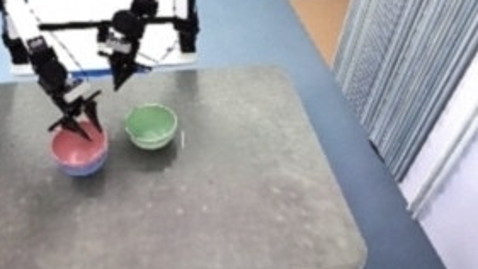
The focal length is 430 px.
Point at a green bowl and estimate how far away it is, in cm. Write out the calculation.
Position in the image: (164, 125)
Opposite edges: (124, 125), (176, 125)
Span in pixels = 176 - 124 = 52 px
True span ≈ 15.2 cm
Distance = focal length × true span / span in pixels = 430 × 15.2 / 52 = 125.7 cm
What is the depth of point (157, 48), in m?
1.592
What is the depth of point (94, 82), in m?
1.456
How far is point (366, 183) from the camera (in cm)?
206.4
